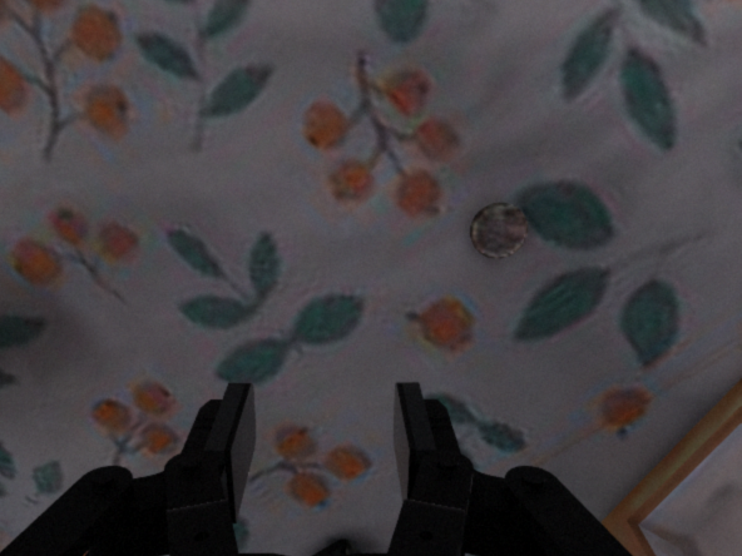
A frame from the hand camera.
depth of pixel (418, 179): 0.278 m.
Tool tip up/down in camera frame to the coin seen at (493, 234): Up.
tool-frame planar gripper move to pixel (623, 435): Right 0.146 m, down 0.079 m.
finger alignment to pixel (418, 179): Right 0.038 m, up 0.048 m.
